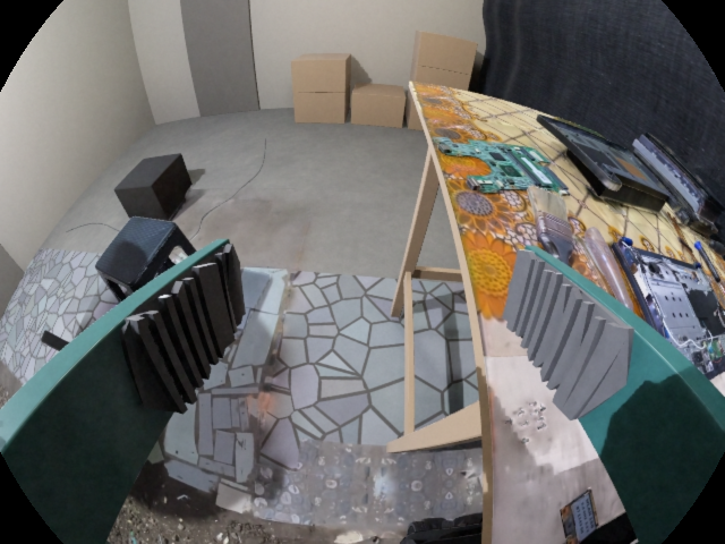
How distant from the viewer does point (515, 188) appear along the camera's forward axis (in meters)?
0.255

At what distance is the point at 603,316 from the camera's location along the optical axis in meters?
0.038

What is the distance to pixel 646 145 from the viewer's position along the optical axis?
380 millimetres

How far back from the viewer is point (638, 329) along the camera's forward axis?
1.21 inches

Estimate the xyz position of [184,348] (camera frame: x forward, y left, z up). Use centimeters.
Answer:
(4.6, 3.6, -1.5)

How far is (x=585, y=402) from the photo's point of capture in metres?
0.038

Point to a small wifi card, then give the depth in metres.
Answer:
[588,492], 0.085 metres

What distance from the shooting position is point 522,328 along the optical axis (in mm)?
67

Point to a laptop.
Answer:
(654,160)

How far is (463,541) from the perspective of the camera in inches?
15.46

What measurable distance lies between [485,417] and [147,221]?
45.21 inches

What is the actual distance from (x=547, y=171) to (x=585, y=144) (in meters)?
0.153

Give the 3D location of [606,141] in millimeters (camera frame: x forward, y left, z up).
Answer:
(352, -477, 256)

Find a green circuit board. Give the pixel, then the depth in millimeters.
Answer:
(513, 163), 293 millimeters

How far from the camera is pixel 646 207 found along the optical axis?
0.286m

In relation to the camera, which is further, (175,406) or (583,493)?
(583,493)

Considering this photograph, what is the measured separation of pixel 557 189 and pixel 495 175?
0.091m

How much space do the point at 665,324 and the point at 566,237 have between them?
132mm

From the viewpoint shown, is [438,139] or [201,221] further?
[201,221]

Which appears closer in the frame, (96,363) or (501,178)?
(96,363)
